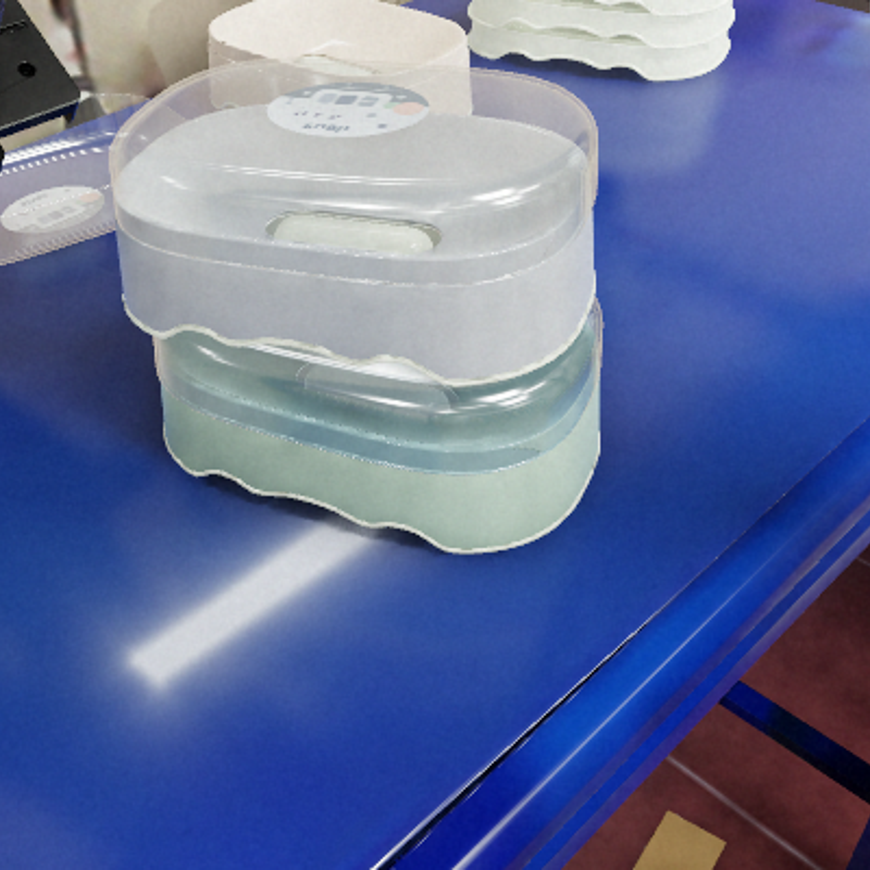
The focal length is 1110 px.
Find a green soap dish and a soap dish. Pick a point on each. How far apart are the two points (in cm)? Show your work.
Green soap dish: pixel (286, 466), depth ≈ 31.5 cm
Soap dish: pixel (494, 344), depth ≈ 27.8 cm
Difference in the image plane ≈ 6.3 cm
Depth difference = 31.5 - 27.8 = 3.7 cm
Straight-line distance = √(difference in the image plane² + depth difference²) = √(6.3² + 3.7²) = 7.3 cm
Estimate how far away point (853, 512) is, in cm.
32.5
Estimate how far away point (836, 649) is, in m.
1.245
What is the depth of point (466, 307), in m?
0.271
